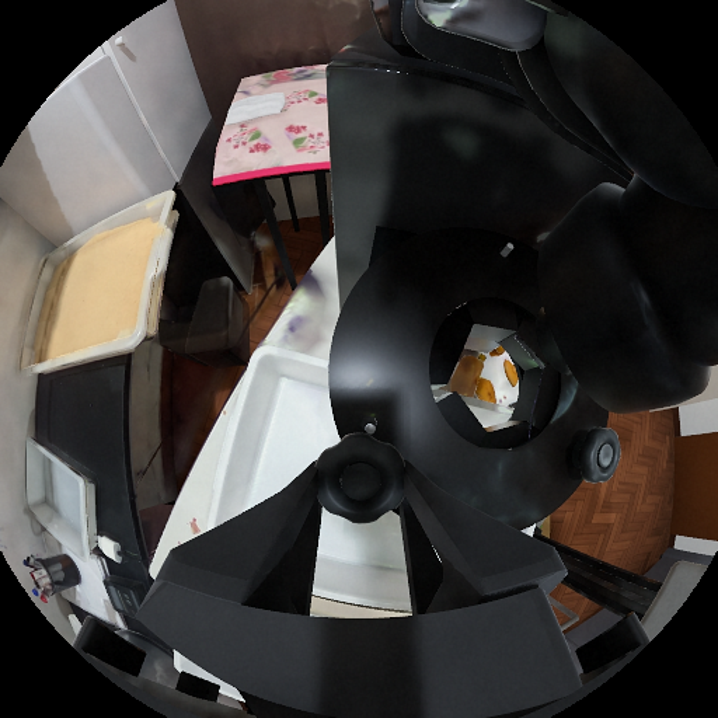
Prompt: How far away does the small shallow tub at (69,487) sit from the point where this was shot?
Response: Roughly 335 millimetres.

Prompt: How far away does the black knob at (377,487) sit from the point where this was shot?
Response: Roughly 95 millimetres.

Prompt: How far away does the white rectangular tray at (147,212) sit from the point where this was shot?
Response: Roughly 434 millimetres.

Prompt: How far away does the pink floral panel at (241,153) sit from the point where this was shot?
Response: Roughly 476 millimetres.

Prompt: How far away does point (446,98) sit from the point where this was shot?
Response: Roughly 96 millimetres.

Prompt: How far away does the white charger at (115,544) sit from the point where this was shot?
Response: Roughly 305 millimetres.

